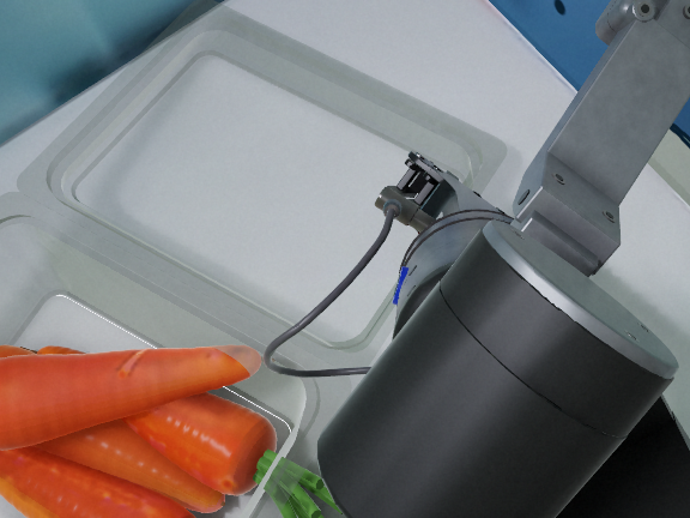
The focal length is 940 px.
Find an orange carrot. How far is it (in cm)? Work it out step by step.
Position in the image: (221, 461)
Endpoints: (179, 467), (225, 399)
Size in the image = √((225 - 179)² + (467 - 399)²) = 82 px
True size ≈ 4.0 cm
Distance = focal length · true size / size in the image = 940 · 4.0 / 82 = 45.9 cm
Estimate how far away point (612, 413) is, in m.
0.213
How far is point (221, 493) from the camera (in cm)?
48.9
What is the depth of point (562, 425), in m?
0.208
